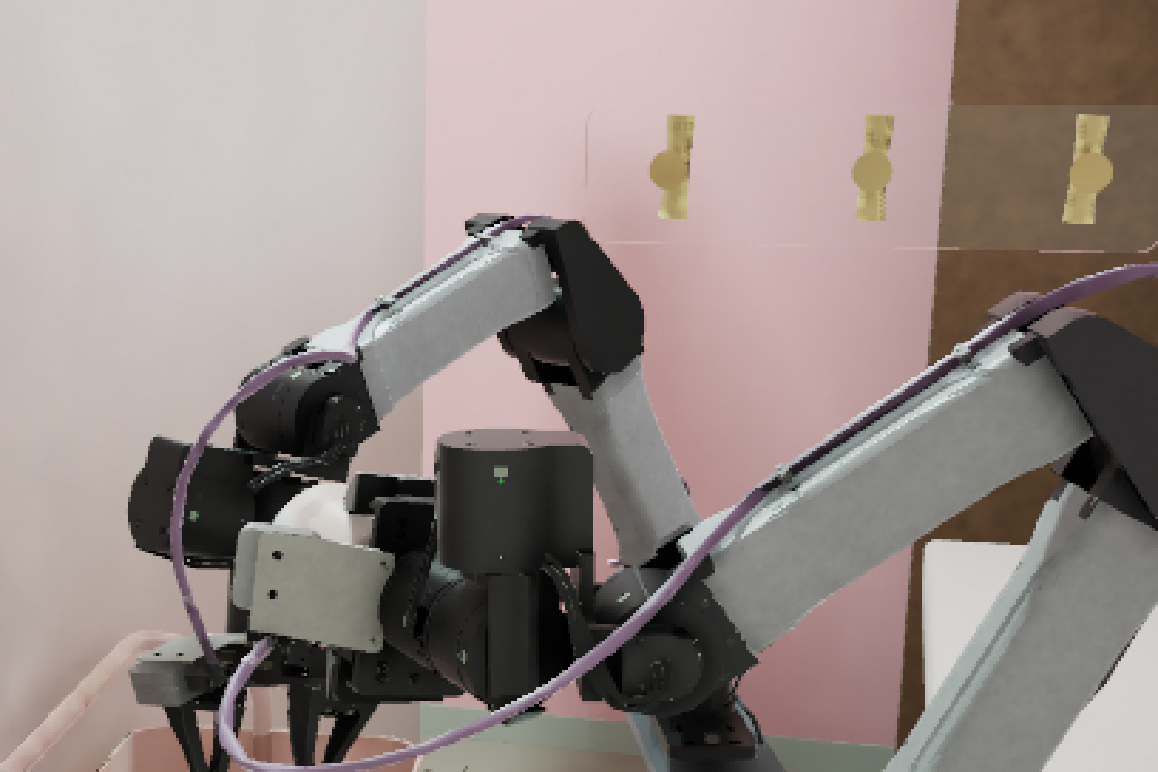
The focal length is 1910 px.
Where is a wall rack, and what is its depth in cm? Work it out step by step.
Location: (779, 177)
Endpoints: (878, 105), (878, 246)
Size in the image = 246 - 105 = 141 px
True size ≈ 4.4 cm
Depth = focal length × true size / size in the image = 1910 × 4.4 / 141 = 59.6 cm
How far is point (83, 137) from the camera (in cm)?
173.2
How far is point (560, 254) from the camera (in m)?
1.298
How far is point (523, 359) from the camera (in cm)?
139.7
